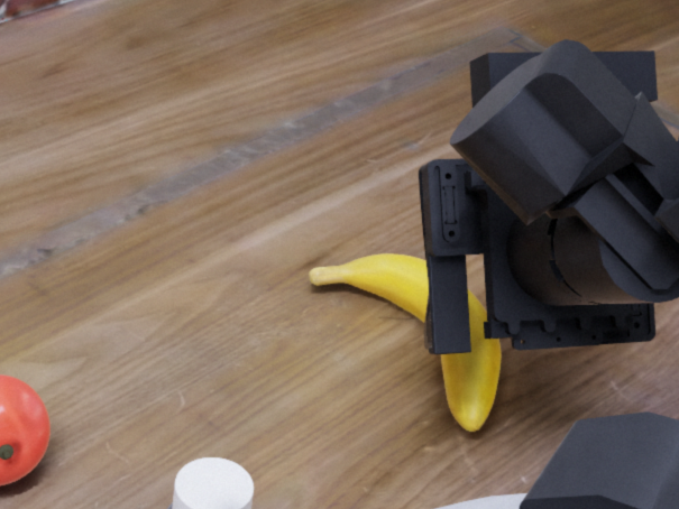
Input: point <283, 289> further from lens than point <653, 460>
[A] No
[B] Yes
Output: B
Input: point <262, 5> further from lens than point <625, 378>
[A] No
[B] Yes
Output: B
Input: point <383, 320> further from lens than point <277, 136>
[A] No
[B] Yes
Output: A
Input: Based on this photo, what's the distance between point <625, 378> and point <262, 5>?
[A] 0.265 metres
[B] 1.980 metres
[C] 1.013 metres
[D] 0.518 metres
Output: D
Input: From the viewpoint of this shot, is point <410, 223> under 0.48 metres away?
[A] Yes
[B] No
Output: B
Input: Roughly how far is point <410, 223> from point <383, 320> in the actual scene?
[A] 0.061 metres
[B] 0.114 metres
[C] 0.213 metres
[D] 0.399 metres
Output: B
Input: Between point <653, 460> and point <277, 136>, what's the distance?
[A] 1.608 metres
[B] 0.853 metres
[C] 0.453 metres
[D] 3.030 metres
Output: B
